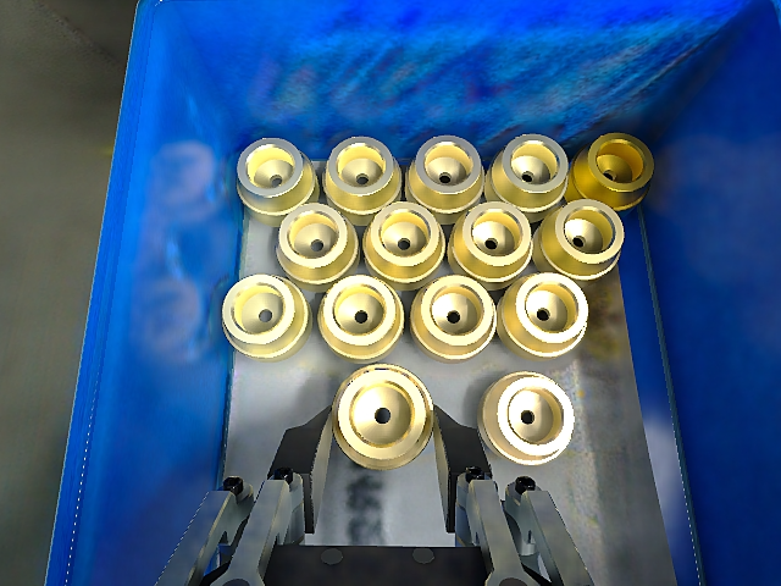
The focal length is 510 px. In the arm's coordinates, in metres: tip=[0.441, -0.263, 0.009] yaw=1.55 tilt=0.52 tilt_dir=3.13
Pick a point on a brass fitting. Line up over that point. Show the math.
Brass fitting: at (488, 219)
Spot straight below the gripper: (384, 415)
Gap right in the image ≈ 0.051 m
Gap up in the image ≈ 0.092 m
Image right, in the arm's axes = (cos(yaw), sin(yaw)) = (cos(1.55), sin(1.55)) = (0.021, 1.000)
Image up, in the arm's axes = (-sin(yaw), cos(yaw)) = (-1.000, 0.021)
Move = gap right * image right + gap up * image up = 0.051 * (0.021, 1.000) + 0.092 * (-1.000, 0.021) = (-0.091, 0.053) m
New position = tip + move = (0.441, -0.263) + (-0.091, 0.053) = (0.350, -0.210) m
Length of the move = sqrt((-0.091)^2 + 0.053^2) = 0.105 m
Lined up to begin with (within 0.02 m)? 0.105 >= 0.02, so no
